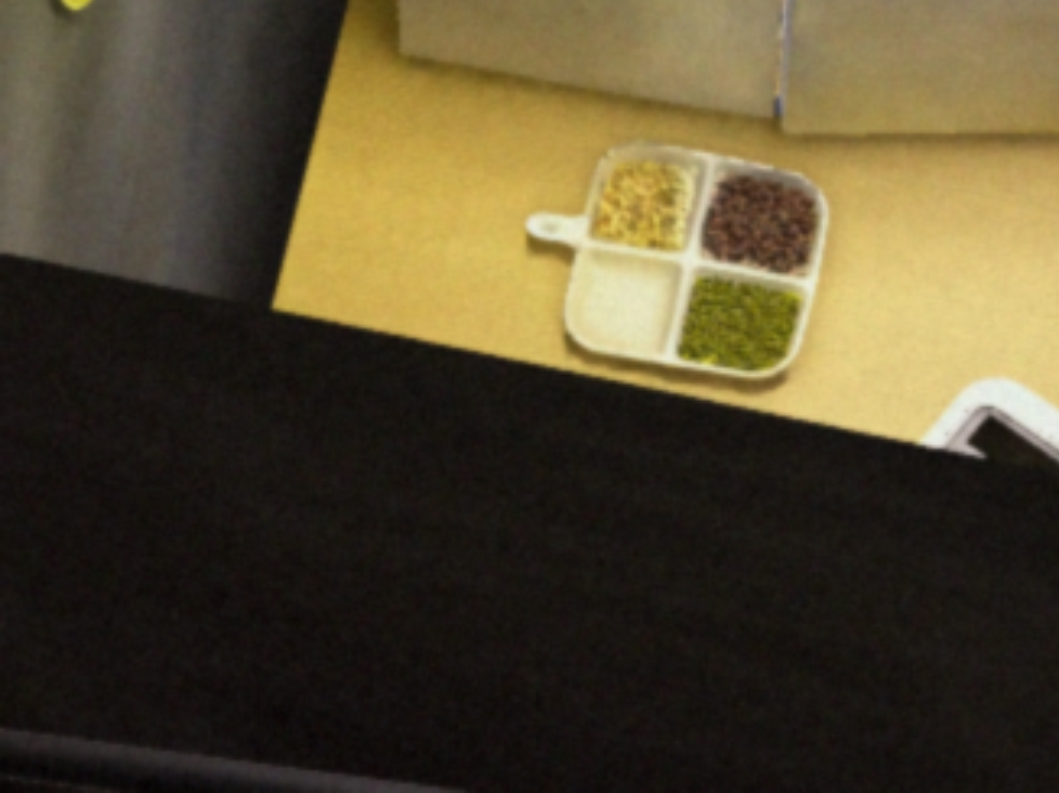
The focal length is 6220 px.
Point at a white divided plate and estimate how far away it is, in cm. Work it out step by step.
Pixel: (651, 235)
Endpoints: (526, 230), (815, 282)
Size in the image = sqrt((815 - 526)^2 + (282 - 230)^2) = 294 px
Physical size ≈ 20.3 cm
Depth = focal length * physical size / size in the image = 6220 * 20.3 / 294 = 429.5 cm
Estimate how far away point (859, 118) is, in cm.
432.1
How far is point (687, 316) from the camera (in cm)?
429.0
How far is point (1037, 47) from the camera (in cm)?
422.7
